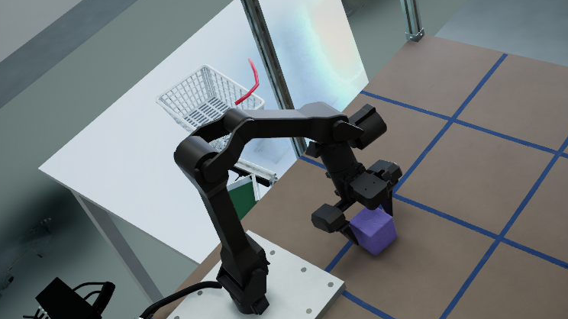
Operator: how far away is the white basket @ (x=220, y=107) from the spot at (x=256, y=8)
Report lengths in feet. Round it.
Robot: 2 ft
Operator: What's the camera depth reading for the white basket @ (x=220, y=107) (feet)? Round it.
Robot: 6 ft
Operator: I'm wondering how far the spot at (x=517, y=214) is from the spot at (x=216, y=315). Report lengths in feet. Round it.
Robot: 2 ft
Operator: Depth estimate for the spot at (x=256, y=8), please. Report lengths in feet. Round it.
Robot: 5 ft
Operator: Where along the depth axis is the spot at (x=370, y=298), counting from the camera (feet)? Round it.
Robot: 4 ft
